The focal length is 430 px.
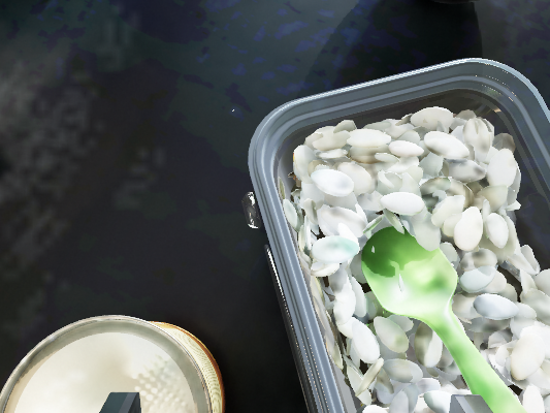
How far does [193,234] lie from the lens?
249mm

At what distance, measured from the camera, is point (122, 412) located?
10.7 cm

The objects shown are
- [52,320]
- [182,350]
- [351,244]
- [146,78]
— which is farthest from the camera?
[146,78]

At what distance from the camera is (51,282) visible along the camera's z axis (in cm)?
24.0

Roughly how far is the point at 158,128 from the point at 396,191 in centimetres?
15.2

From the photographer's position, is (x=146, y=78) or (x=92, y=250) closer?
(x=92, y=250)

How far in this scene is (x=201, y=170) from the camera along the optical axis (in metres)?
0.261

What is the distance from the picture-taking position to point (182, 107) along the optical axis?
0.895ft

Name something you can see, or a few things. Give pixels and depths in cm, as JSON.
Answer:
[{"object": "green spoon", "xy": [418, 276], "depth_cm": 20.5}, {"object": "tin", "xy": [188, 361], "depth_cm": 17.4}]

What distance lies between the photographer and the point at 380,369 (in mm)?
189

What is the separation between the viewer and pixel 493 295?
203mm

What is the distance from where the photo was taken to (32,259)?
24.3cm

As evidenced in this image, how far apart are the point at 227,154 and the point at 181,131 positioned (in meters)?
0.033

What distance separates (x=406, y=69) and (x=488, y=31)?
6.7cm

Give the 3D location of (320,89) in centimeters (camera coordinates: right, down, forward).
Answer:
(3.0, -7.6, 27.8)

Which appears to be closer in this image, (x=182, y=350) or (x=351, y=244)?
(x=182, y=350)

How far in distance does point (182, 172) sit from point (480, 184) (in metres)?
0.167

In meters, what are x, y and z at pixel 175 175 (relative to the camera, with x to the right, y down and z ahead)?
(-0.060, -0.019, 0.260)
